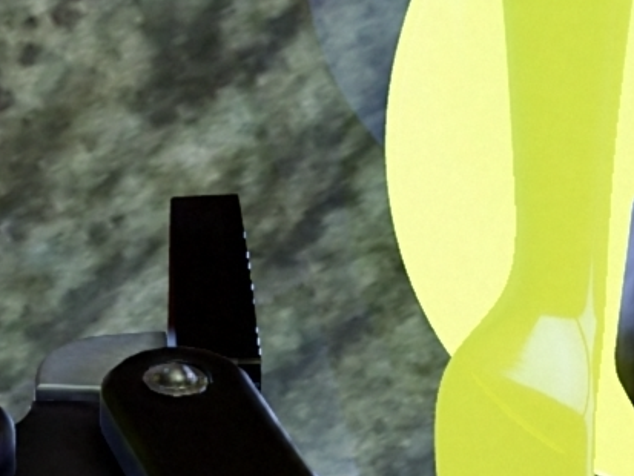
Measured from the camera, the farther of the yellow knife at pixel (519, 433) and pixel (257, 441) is the yellow knife at pixel (519, 433).
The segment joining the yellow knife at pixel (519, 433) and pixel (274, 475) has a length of 0.116 meters.
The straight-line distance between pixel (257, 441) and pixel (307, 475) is 0.005 meters.
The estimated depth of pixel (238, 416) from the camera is 0.118 meters.
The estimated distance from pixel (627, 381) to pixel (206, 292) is 0.054 meters.
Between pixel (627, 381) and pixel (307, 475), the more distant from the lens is pixel (627, 381).
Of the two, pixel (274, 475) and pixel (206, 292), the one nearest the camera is pixel (274, 475).
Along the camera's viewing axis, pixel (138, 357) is 0.125 meters out.
